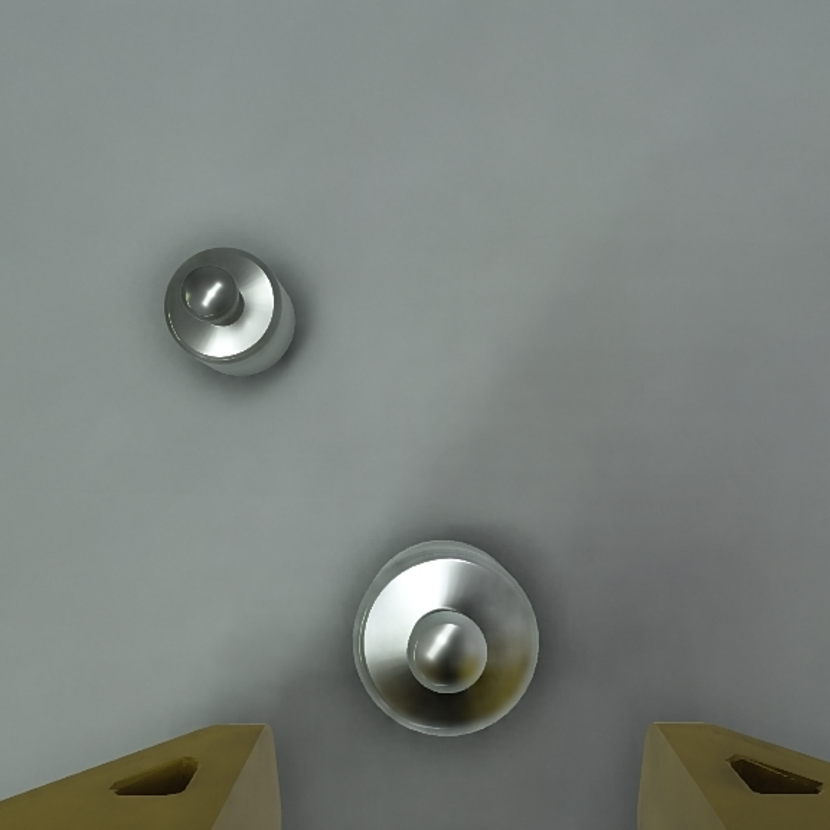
Operator: If the hand keeps moving straight where it points, how far until the fingertips are level with pixel x=572, y=345?
1) 2 inches
2) 3 inches
Robot: 1) 2 inches
Operator: Estimate the left/right move needed to align the gripper with pixel x=682, y=512.
1) right: 1 inch
2) left: 1 inch
Robot: 1) right: 1 inch
Operator: Question for the scene: gripper goes 2.1 inches ahead in its facing direction — is pixel x=682, y=512 still beyond it?
1) No
2) Yes
Robot: 1) No
Operator: Work out how far the silver weight at pixel x=471, y=649 is from the camera's viewpoint.
1) 3 inches
2) 4 inches
3) 6 inches
Robot: 2) 4 inches
Operator: If the jaws kept going straight ahead, would they pass within 2 inches of pixel x=572, y=345?
1) Yes
2) No
Robot: 1) Yes
